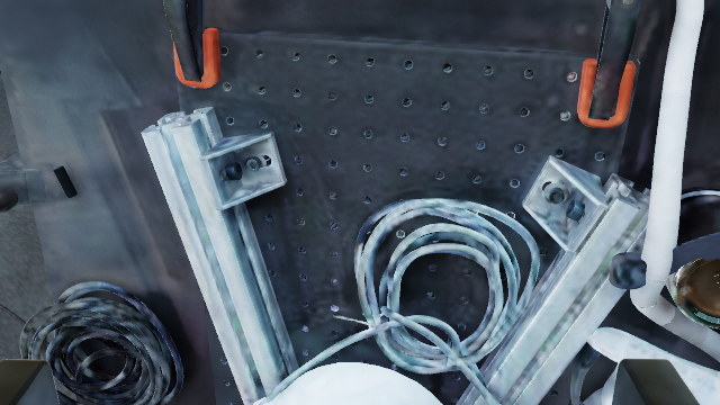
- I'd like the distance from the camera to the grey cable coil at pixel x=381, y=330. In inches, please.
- approx. 19.9in
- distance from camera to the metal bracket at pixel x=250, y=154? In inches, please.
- approx. 19.4in
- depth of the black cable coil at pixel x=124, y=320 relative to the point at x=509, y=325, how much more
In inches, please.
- approx. 4.3in
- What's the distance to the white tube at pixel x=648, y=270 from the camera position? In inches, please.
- approx. 15.8in
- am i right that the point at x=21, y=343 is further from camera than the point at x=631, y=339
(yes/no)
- yes
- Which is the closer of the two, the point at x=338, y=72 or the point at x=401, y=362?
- the point at x=338, y=72
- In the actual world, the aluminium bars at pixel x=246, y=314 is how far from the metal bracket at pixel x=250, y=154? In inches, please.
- approx. 4.8in
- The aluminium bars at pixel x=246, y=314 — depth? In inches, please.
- approx. 20.4in
